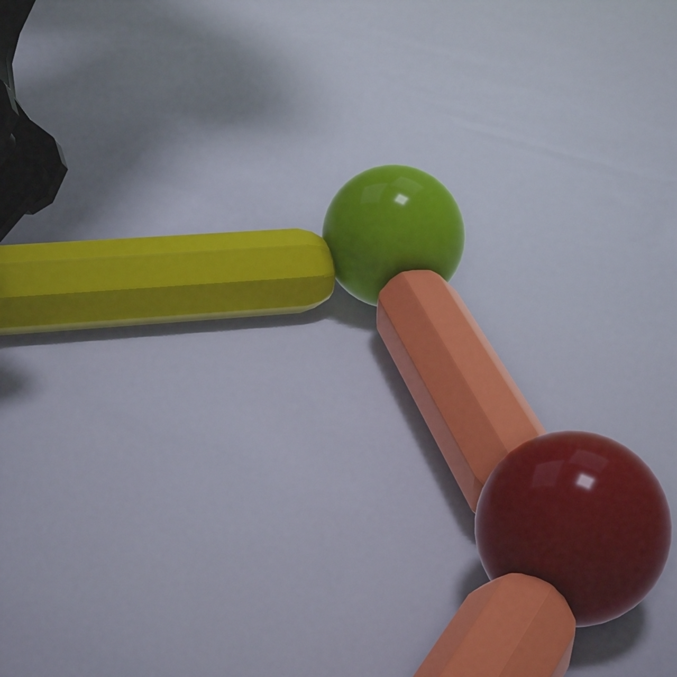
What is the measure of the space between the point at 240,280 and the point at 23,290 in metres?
0.048

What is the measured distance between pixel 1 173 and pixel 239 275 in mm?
66

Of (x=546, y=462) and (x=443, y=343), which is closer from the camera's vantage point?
(x=546, y=462)

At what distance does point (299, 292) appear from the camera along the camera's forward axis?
1.172ft

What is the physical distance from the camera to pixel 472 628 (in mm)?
243

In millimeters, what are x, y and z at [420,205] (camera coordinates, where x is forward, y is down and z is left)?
(353, -30, -19)

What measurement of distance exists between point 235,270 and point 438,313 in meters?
0.050

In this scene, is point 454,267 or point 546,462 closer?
point 546,462

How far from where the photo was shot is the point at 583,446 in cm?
26.3

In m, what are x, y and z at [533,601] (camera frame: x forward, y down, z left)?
(0.250, 0.042, -0.031)

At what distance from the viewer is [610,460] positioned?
0.856 feet

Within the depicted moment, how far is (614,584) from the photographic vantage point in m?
0.257

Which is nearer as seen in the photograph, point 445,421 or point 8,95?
point 8,95

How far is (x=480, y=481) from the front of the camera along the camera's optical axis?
289 mm

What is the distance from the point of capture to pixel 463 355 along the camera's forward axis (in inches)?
12.50

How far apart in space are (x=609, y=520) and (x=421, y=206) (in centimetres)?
11.8

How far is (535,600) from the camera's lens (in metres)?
0.250
